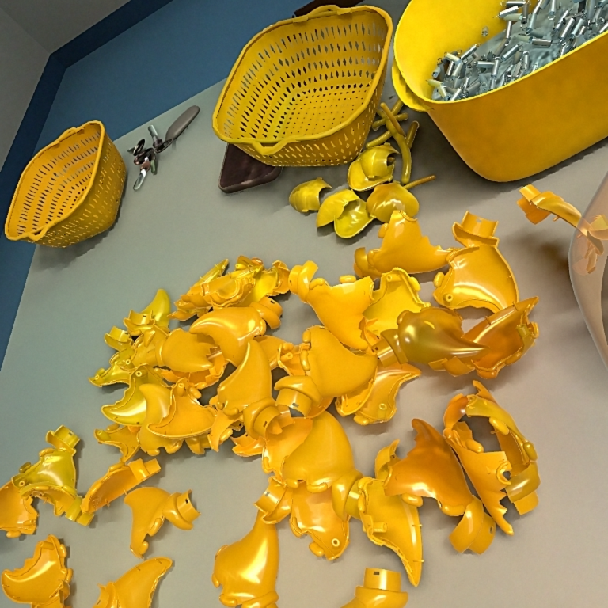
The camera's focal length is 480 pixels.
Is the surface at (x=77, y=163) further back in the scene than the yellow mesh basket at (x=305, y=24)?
yep
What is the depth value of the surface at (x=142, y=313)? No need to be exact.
approx. 52 centimetres
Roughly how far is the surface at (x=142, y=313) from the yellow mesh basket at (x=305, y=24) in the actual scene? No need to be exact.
approx. 35 centimetres
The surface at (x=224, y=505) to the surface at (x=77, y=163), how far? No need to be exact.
approx. 57 centimetres
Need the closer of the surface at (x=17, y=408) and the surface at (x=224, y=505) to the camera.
the surface at (x=224, y=505)
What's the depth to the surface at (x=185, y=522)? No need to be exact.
approx. 39 centimetres
